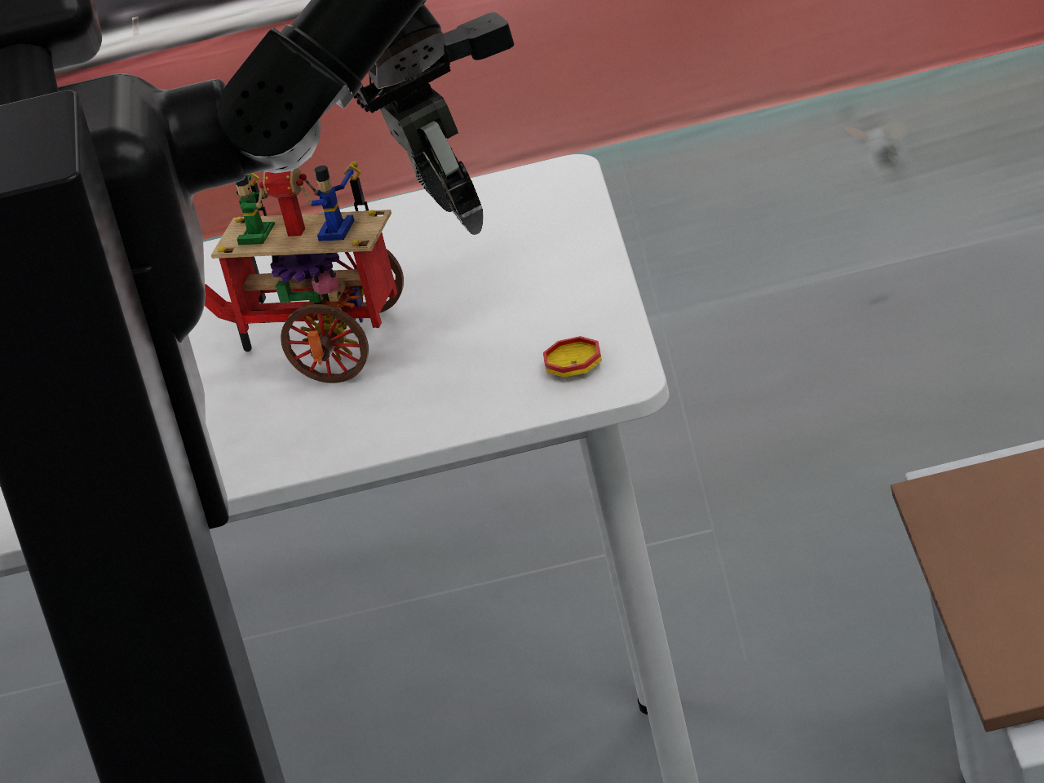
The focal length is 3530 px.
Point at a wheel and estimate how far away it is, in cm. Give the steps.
Location: (336, 337)
Edges: (284, 323), (365, 363)
Apparent span = sqrt((365 - 284)^2 + (363 - 323)^2) = 90 px
Real span: about 10.0 cm
Depth = focal length * real span / apparent span = 3530 * 10.0 / 90 = 392.2 cm
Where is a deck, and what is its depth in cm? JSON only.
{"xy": [294, 224], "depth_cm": 391.4}
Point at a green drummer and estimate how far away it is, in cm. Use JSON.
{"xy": [255, 220], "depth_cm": 392.5}
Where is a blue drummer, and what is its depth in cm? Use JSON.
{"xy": [325, 183], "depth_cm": 387.5}
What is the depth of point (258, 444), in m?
3.859
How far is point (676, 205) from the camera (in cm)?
580.1
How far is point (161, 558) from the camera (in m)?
3.186
